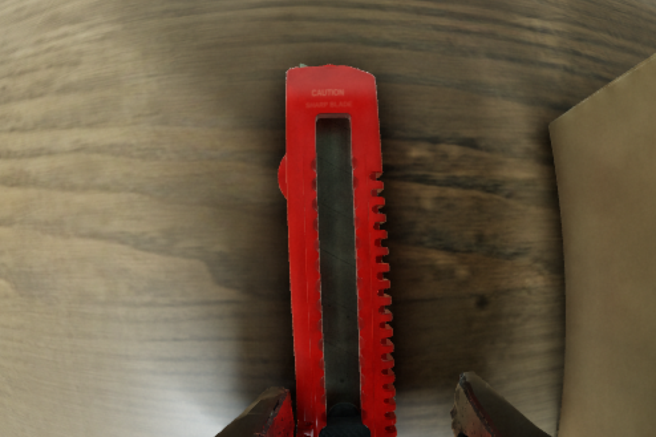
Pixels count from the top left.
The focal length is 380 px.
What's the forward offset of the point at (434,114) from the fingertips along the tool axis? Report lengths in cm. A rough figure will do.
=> about 4 cm
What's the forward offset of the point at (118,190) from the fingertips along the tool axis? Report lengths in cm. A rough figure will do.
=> about 3 cm
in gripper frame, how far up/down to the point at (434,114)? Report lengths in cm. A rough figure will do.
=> up by 7 cm
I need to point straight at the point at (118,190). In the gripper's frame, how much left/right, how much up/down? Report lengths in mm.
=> left by 75 mm, up by 48 mm
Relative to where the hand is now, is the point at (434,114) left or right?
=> right
